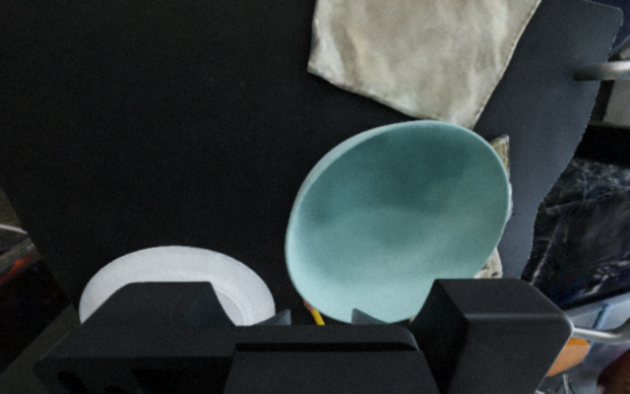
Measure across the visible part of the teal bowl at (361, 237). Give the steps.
Physical span: about 17.4 cm
Opposite edges: (293, 285), (495, 151)
Span in the image = sqrt((495 - 293)^2 + (285 - 151)^2) = 242 px
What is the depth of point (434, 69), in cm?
19.0
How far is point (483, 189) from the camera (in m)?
0.19
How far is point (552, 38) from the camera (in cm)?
19.9
